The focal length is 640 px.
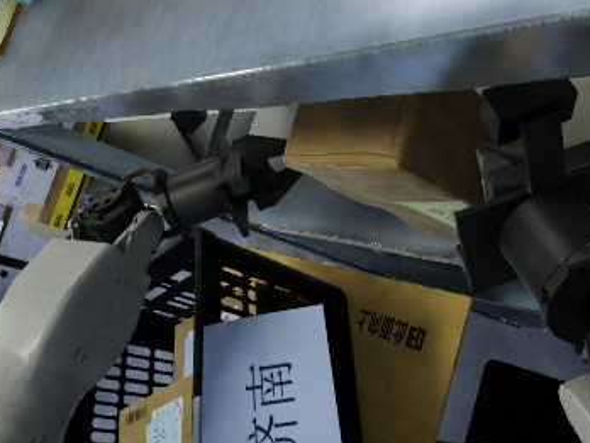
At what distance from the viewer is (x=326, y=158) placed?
51.1 centimetres

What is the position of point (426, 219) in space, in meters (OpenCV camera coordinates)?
(0.127, -0.002, 0.621)

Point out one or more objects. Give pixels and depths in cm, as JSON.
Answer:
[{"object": "flat tan board", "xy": [409, 333], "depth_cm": 82.3}]

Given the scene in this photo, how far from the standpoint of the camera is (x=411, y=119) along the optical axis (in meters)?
0.459

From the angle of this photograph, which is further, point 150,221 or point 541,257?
point 150,221

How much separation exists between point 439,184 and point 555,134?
0.479 feet

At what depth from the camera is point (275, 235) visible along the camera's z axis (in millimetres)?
1068

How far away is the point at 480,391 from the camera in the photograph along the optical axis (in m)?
1.544

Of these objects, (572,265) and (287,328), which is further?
(287,328)

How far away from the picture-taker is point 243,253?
0.810m

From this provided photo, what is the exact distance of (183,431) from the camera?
0.772m

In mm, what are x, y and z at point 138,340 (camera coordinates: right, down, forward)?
(-248, 188, 1016)

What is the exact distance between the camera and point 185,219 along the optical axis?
623 millimetres

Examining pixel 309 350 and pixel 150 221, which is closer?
pixel 150 221

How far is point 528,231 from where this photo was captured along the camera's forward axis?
0.368 metres

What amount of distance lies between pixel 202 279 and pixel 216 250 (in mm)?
47

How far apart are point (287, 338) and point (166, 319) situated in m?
0.397

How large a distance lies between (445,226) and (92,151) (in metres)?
0.480
